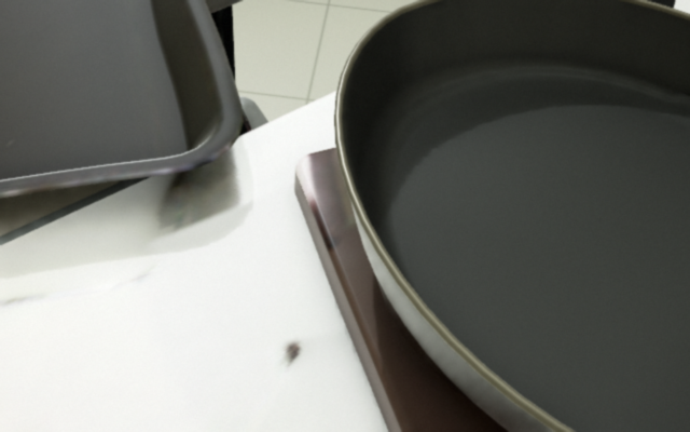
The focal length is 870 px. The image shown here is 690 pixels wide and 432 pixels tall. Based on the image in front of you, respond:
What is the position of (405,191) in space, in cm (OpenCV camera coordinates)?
(2.2, -0.9, 31.0)

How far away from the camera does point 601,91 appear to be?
35.4cm

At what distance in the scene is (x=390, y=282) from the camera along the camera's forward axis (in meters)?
0.246

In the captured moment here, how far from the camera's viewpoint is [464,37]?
1.136ft

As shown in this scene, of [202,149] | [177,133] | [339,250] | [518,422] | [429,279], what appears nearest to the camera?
[518,422]

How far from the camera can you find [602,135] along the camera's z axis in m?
0.337

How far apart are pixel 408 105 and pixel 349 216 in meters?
0.051

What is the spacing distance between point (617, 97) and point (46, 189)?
0.224m

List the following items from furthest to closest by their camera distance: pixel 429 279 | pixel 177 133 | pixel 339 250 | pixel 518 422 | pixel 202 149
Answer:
pixel 177 133 > pixel 202 149 > pixel 339 250 > pixel 429 279 > pixel 518 422

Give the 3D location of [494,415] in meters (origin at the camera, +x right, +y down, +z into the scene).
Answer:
(0.041, 0.054, 0.237)

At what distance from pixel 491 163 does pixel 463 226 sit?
3.4 centimetres

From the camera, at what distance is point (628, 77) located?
0.358 meters

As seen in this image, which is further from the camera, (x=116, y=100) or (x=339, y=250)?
(x=116, y=100)

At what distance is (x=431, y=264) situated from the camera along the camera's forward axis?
0.288 m

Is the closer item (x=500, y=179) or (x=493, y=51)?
(x=500, y=179)

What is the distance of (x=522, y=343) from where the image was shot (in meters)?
0.270

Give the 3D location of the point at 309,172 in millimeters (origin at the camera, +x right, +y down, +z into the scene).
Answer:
(-14, -17, 339)

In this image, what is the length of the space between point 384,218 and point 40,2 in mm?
230

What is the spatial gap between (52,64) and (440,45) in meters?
0.178

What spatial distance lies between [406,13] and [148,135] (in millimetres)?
122

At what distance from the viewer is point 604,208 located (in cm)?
31.1

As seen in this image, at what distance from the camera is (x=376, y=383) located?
0.939 feet

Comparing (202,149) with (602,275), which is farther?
(202,149)
